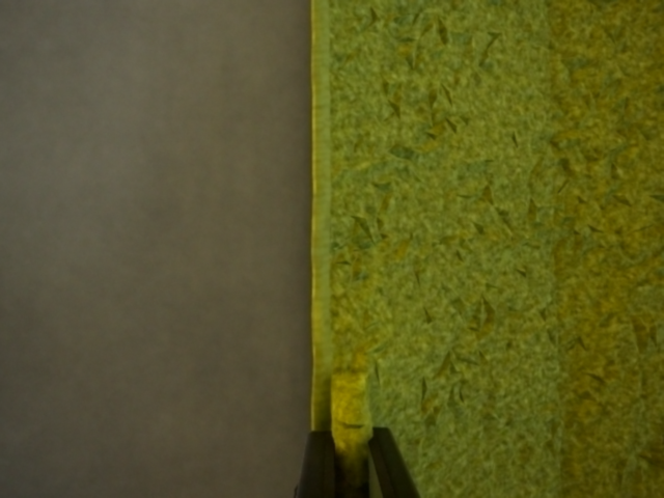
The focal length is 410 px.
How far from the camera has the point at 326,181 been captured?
101mm

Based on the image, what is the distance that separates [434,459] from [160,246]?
10.3 cm

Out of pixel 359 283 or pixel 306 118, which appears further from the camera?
pixel 306 118

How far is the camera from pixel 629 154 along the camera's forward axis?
13.0 centimetres

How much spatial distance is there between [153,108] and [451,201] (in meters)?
0.100

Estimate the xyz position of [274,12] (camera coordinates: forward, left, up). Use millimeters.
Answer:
(136, 19, 78)

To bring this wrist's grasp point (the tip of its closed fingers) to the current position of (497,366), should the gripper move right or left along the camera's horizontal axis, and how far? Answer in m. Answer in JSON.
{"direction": "right", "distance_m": 0.043}

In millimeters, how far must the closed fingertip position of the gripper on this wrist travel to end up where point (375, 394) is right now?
17

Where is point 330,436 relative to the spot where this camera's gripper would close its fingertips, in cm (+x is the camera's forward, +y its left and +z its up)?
(-0.6, 0.4, 1.1)

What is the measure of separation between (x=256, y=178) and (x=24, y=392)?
101 mm

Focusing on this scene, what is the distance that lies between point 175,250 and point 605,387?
0.462 feet

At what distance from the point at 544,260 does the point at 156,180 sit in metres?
0.126

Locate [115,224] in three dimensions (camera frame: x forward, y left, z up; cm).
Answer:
(13.3, 7.0, 0.8)

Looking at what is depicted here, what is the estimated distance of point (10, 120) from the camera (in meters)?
0.134

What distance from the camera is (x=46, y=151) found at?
0.439 ft

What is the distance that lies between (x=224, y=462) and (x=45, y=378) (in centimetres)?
6.3

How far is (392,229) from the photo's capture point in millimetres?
108

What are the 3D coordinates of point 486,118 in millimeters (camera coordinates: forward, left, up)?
(122, -46, 39)

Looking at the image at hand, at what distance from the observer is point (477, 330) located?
117 mm

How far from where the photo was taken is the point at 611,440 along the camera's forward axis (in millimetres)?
125

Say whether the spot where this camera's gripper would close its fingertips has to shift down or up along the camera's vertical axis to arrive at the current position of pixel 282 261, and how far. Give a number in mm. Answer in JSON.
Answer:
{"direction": "up", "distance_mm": 46}

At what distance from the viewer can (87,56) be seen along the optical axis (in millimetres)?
135

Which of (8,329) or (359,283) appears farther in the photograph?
(8,329)

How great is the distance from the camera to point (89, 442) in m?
0.130

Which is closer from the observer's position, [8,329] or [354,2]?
[354,2]
